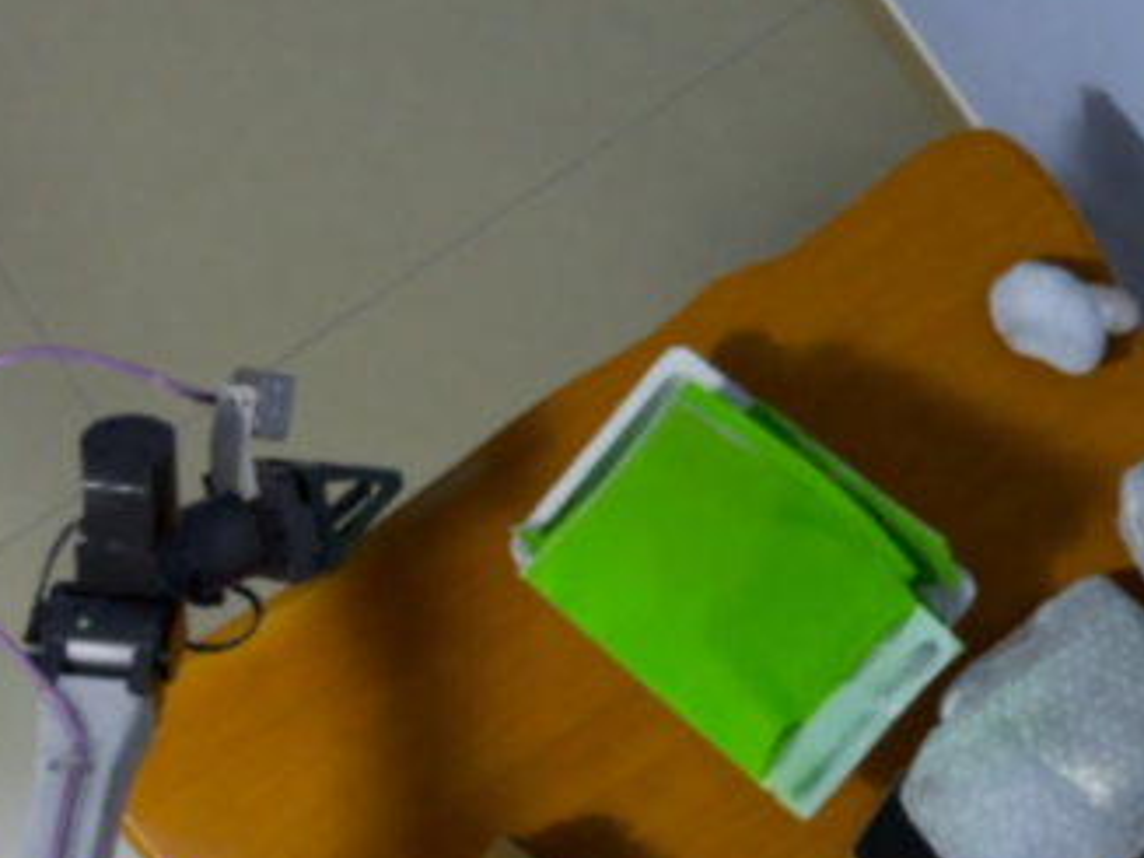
Side to side, the width of the green mailer bag at [792, 663] is about 0.17 m.
In real life, the green mailer bag at [792, 663] is about 0.24 m long.
